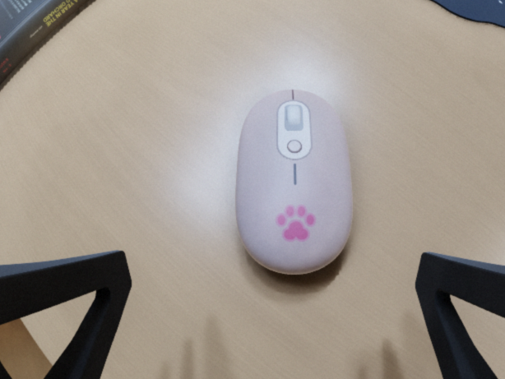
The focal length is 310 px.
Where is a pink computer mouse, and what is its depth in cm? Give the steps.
Pixel: (298, 128)
Opposite edges: (236, 182), (350, 182)
Apparent span = 350 − 236 = 114 px
Physical span ≈ 5.8 cm
Distance = focal length × physical span / apparent span = 310 × 5.8 / 114 = 15.8 cm
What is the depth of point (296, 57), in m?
0.214
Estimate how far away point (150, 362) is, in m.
0.140
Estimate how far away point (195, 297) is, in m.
0.156
